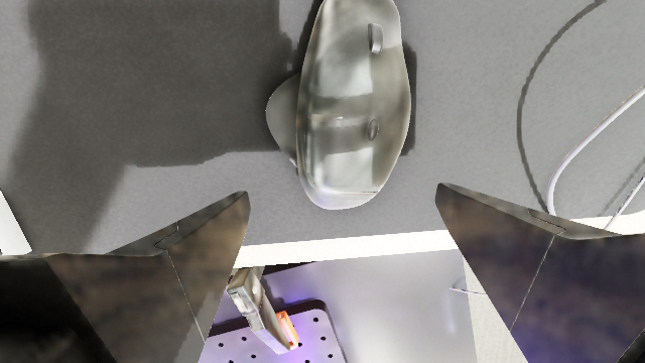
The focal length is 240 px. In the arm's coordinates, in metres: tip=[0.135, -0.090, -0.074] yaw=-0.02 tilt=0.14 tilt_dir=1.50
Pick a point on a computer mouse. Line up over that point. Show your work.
Computer mouse: at (332, 132)
Where the gripper would land: (339, 184)
Offset right in the image ≈ -0.004 m
Offset up in the image ≈ 0.028 m
Image right, in the arm's axes = (cos(yaw), sin(yaw)) = (cos(-0.02), sin(-0.02)) = (1.000, -0.020)
Image up, in the arm's axes = (-sin(yaw), cos(yaw)) = (0.020, 1.000)
Move = offset right * image right + offset up * image up = -0.004 * (1.000, -0.020) + 0.028 * (0.020, 1.000) = (-0.003, 0.028) m
New position = tip + move = (0.135, -0.090) + (-0.003, 0.028) = (0.132, -0.062) m
Length of the move = sqrt((-0.003)^2 + 0.028^2) = 0.028 m
Lined up before the move (within 0.02 m)? 0.028 >= 0.02, so no
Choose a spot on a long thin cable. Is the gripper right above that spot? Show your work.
Long thin cable: at (611, 117)
Where the gripper would land: (339, 184)
Offset right in the image ≈ 0.134 m
Offset up in the image ≈ 0.029 m
Image right, in the arm's axes = (cos(yaw), sin(yaw)) = (cos(-0.02), sin(-0.02)) = (1.000, -0.020)
Image up, in the arm's axes = (-sin(yaw), cos(yaw)) = (0.020, 1.000)
Move = offset right * image right + offset up * image up = 0.134 * (1.000, -0.020) + 0.029 * (0.020, 1.000) = (0.135, 0.026) m
New position = tip + move = (0.135, -0.090) + (0.135, 0.026) = (0.270, -0.064) m
Length of the move = sqrt(0.135^2 + 0.026^2) = 0.137 m
Lined up (within 0.02 m)? 0.137 >= 0.02, so no
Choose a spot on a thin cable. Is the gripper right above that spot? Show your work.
Thin cable: at (620, 210)
Where the gripper would land: (339, 184)
Offset right in the image ≈ 0.206 m
Offset up in the image ≈ -0.041 m
Image right, in the arm's axes = (cos(yaw), sin(yaw)) = (cos(-0.02), sin(-0.02)) = (1.000, -0.020)
Image up, in the arm's axes = (-sin(yaw), cos(yaw)) = (0.020, 1.000)
Move = offset right * image right + offset up * image up = 0.206 * (1.000, -0.020) + (-0.041) * (0.020, 1.000) = (0.205, -0.045) m
New position = tip + move = (0.135, -0.090) + (0.205, -0.045) = (0.340, -0.135) m
Length of the move = sqrt(0.205^2 + (-0.045)^2) = 0.210 m
Lined up (within 0.02 m)? 0.210 >= 0.02, so no
